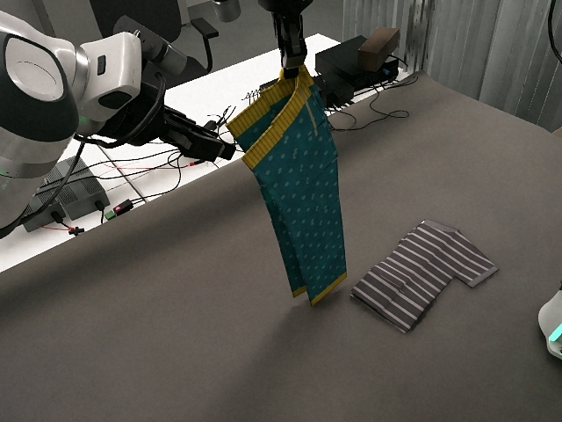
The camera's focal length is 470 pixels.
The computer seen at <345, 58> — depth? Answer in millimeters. Around 1884 millimeters.
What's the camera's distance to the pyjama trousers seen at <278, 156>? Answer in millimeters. Around 750 millimeters.
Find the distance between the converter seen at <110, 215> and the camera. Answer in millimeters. Around 1351 millimeters.
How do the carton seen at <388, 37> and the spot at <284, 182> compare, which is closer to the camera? The spot at <284, 182>.
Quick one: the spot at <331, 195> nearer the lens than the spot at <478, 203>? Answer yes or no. Yes.
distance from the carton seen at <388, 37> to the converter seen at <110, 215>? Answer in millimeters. Around 1234 millimeters.
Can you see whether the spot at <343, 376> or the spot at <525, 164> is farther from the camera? The spot at <525, 164>.
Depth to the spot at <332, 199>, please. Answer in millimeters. Around 906 millimeters.
